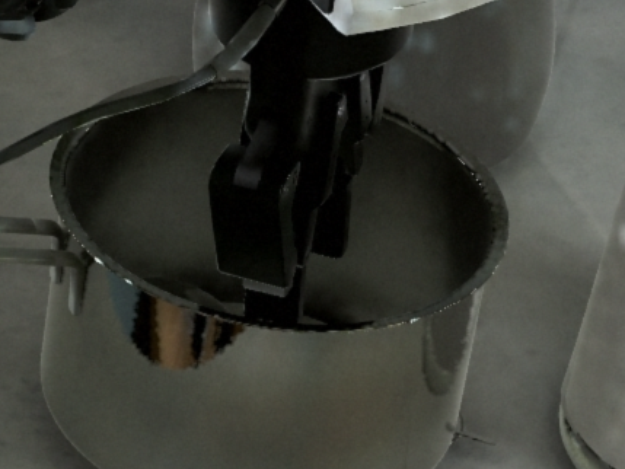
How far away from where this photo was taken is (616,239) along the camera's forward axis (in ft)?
5.204

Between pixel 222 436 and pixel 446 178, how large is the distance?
0.503 ft

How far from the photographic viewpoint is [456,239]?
1.612 m

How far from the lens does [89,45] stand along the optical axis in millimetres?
1832

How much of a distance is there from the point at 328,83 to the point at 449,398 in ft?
0.436

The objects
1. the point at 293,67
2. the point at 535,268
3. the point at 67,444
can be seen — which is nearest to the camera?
the point at 293,67

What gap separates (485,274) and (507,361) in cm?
14.6

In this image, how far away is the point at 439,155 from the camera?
1611mm

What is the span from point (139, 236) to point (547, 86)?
0.233 meters

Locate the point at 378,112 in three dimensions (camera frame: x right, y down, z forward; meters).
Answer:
(0.025, -0.046, 1.599)

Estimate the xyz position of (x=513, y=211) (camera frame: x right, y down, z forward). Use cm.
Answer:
(8.5, -1.0, 176.8)

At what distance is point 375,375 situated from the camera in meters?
1.519

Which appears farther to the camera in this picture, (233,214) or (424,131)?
(424,131)

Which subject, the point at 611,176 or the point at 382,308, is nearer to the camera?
the point at 382,308

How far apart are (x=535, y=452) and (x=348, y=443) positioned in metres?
0.119

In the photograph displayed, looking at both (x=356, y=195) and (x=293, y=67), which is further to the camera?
(x=356, y=195)

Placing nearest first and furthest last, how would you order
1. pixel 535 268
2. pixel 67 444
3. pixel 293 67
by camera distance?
pixel 293 67 < pixel 67 444 < pixel 535 268

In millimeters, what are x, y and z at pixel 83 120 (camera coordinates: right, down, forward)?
(-77, -38, 1413)

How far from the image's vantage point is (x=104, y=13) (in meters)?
1.856

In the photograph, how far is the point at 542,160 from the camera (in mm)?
1805

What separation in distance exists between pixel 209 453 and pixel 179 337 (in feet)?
0.163

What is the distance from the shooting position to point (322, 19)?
4.837 feet

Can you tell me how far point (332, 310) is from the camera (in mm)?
1671
